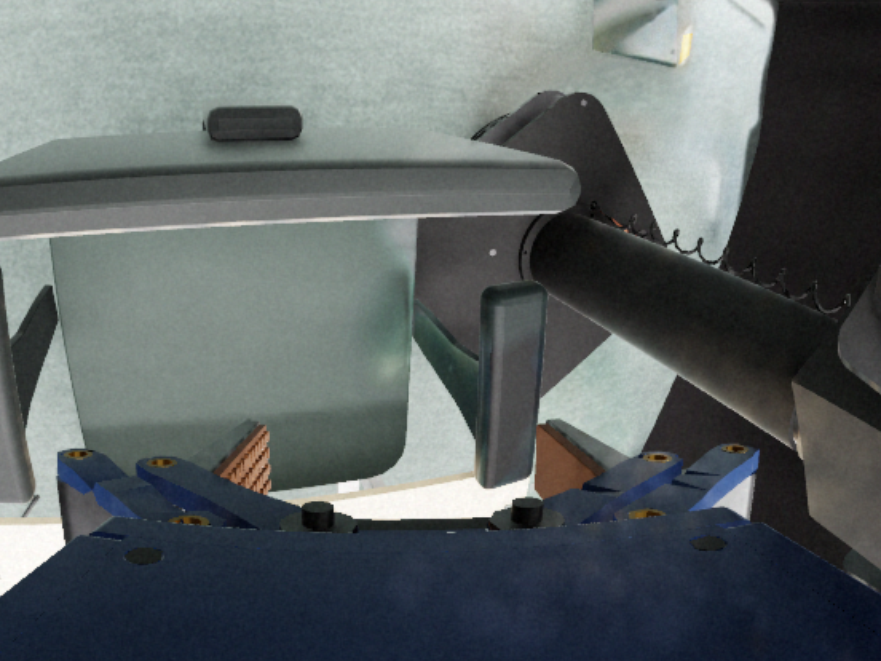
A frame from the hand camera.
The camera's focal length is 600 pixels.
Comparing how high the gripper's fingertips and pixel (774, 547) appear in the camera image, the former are higher.
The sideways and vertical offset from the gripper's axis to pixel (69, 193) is 19 cm to the left and 10 cm up.
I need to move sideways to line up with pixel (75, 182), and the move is 18 cm to the left.
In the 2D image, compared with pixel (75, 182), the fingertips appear lower.
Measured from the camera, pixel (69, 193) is 31 cm away.
